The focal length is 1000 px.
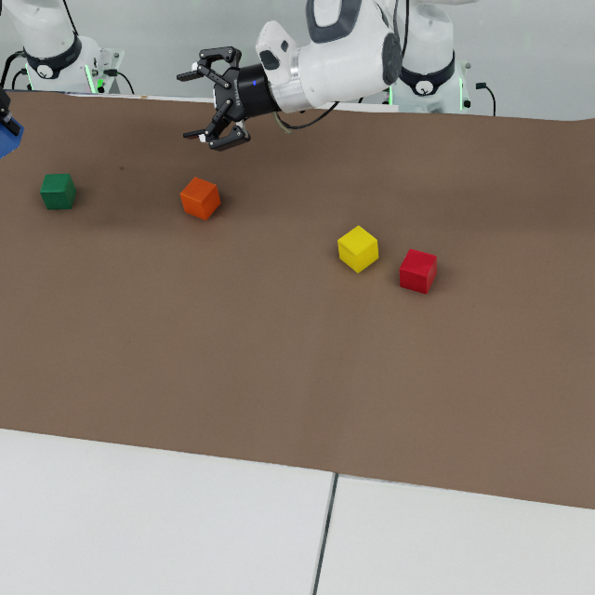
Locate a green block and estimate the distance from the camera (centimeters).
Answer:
[60, 193], 187.0 centimeters

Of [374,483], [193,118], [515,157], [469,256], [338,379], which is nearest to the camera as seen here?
[374,483]

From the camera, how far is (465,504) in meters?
1.445

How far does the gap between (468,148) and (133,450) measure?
838 millimetres

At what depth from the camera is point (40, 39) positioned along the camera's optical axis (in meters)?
2.115

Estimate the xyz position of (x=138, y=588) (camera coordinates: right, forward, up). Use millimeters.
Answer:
(-225, 1411, -410)

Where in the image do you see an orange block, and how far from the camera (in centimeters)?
(197, 200), 180.9 centimeters

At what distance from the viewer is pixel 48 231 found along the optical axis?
1.873m

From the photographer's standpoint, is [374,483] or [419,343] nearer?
[374,483]

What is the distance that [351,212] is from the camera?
1809 mm

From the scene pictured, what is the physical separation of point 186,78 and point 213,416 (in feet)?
1.721

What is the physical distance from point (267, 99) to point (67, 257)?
0.575 m

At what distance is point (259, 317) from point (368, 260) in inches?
8.34

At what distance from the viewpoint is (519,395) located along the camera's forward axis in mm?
1533

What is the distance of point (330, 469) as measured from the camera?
4.888 ft

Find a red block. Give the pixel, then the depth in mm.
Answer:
(424, 265), 1653 mm

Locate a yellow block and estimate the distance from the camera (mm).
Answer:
(362, 247), 1691 mm

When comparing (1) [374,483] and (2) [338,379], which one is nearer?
(1) [374,483]

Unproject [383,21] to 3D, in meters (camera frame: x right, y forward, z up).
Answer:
(0.122, 1.417, 0.390)

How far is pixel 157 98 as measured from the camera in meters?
2.084

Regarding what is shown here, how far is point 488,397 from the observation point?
1.537 m
